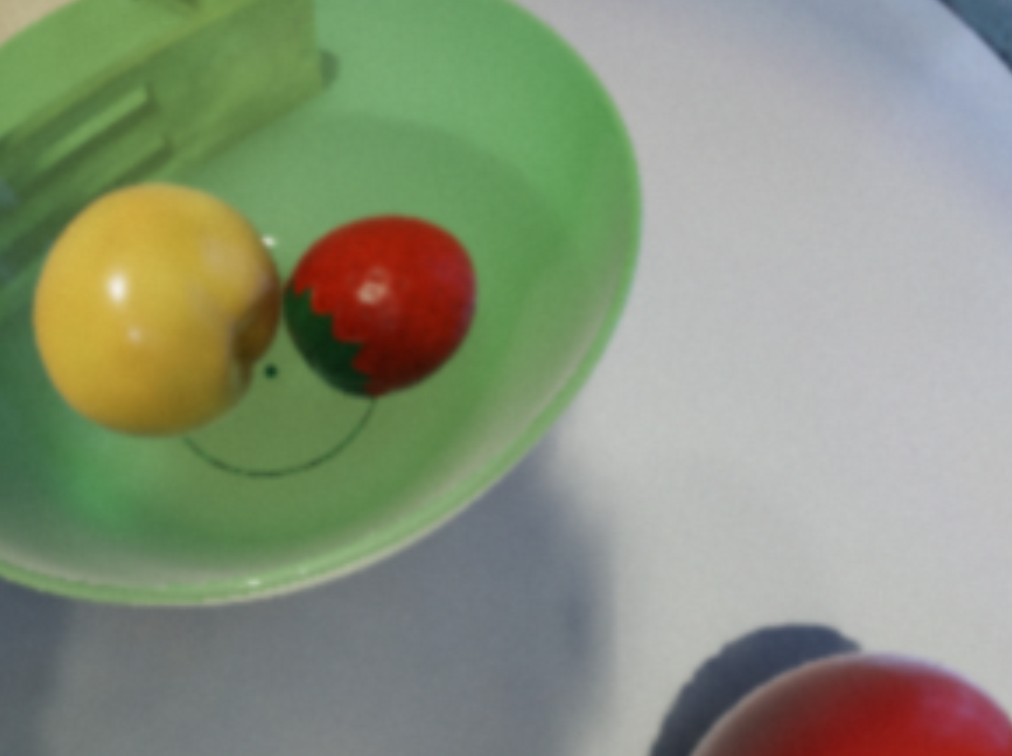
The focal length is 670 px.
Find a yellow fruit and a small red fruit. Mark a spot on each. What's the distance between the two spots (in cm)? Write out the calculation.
Yellow fruit: at (183, 341), depth ≈ 12.8 cm
Small red fruit: at (386, 288), depth ≈ 14.0 cm
Difference in the image plane ≈ 4.2 cm
Depth difference = 14.0 − 12.8 = 1.2 cm
Total distance = √(difference in the image plane² + depth difference²) = √(4.2² + 1.2²) = 4.4 cm
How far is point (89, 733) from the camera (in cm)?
13.6
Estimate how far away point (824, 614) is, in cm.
15.3
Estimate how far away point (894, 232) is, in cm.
21.4
